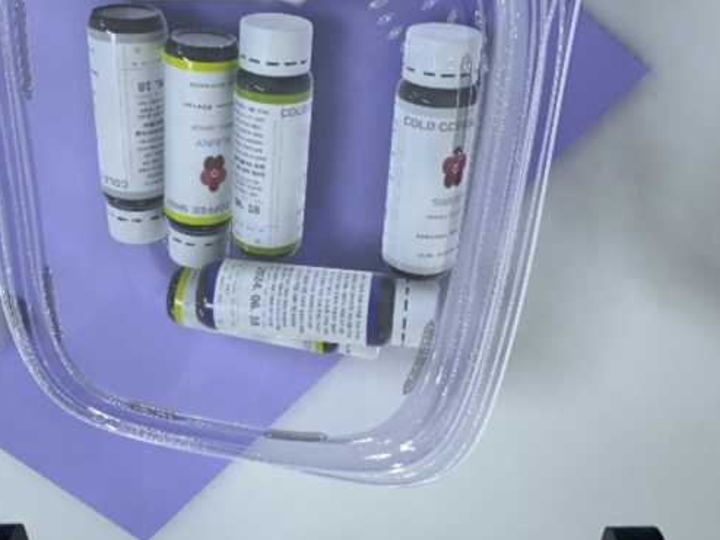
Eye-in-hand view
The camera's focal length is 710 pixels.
Input: To point the jaws dead-on at pixel (105,536), how much should they move horizontally and vertically in the gripper's own frame, in millimetres? Leave out the unit. Positive means right and up.
Output: -113, -237
Input: How far am I from pixel (230,488), measured at the fingertips, in millimetres? Leave out the unit.
Output: 239
Input: would 97 mm of forward travel leave the gripper short of pixel (105,536)
Output: Yes.
